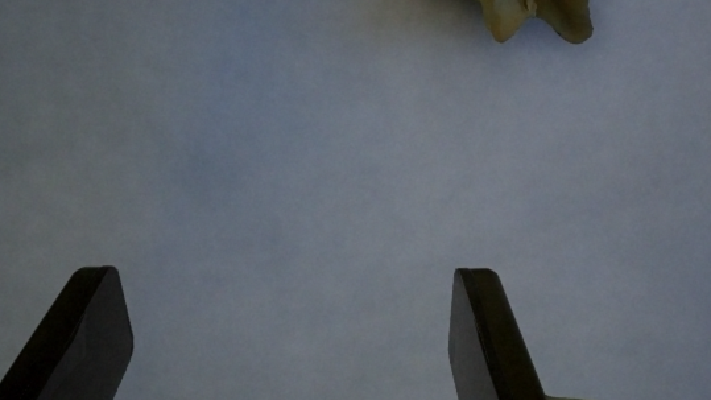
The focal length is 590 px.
Can you tell me how I should move the hand, sideways, vertically and forward or back, to get to the point at column 190, row 78?
a. left: 43mm, up: 7mm and forward: 98mm
b. right: 43mm, up: 7mm and forward: 98mm
a
